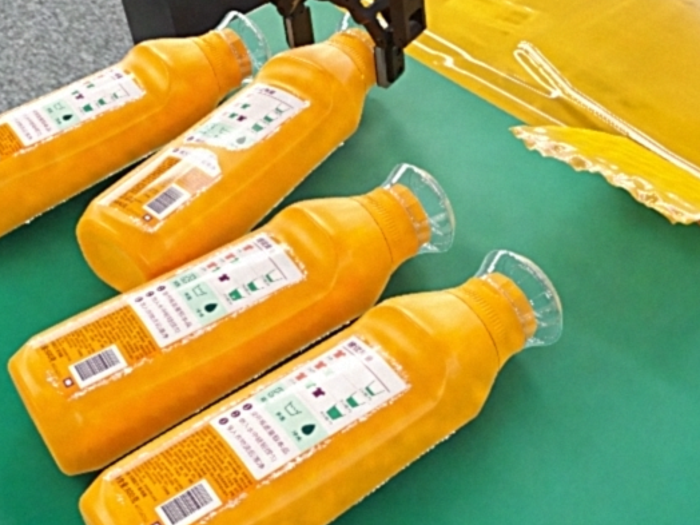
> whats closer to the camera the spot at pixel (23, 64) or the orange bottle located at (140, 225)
The orange bottle located at (140, 225) is closer to the camera.
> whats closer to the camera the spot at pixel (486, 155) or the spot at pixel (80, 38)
The spot at pixel (486, 155) is closer to the camera.
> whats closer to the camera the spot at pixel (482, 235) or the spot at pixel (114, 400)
The spot at pixel (114, 400) is closer to the camera.
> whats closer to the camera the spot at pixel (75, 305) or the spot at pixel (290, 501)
The spot at pixel (290, 501) is closer to the camera.
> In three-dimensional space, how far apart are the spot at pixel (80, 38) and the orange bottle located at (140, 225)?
My estimate is 66.1 inches.
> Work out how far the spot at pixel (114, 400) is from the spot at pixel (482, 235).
The distance is about 11.0 inches.
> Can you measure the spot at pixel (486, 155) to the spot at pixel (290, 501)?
Estimated: 13.5 inches.
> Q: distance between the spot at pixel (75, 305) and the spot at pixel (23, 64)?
Just about 63.2 inches.
